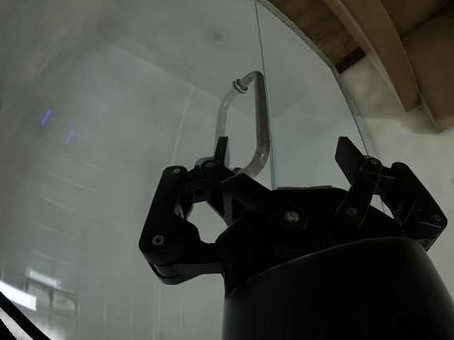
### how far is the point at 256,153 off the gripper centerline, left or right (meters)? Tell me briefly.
My estimate is 0.017 m to the left.

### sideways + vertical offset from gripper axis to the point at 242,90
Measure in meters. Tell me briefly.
Shift 0.037 m to the left and 0.015 m down.

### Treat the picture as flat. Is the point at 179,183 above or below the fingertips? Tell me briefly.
In the picture, the point at 179,183 is below the fingertips.

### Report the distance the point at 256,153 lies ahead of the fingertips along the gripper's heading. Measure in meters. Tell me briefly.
0.076 m in the pointing direction.

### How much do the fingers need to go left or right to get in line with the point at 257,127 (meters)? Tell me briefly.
Something like 0.015 m to the left.

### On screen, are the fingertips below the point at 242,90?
Yes.

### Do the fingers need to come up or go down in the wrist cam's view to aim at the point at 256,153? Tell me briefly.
Go down to aim at the point at 256,153.

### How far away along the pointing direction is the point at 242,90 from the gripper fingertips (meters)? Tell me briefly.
0.249 m more.

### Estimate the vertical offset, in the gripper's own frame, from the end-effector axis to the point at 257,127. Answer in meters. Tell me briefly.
It's 0.036 m down.

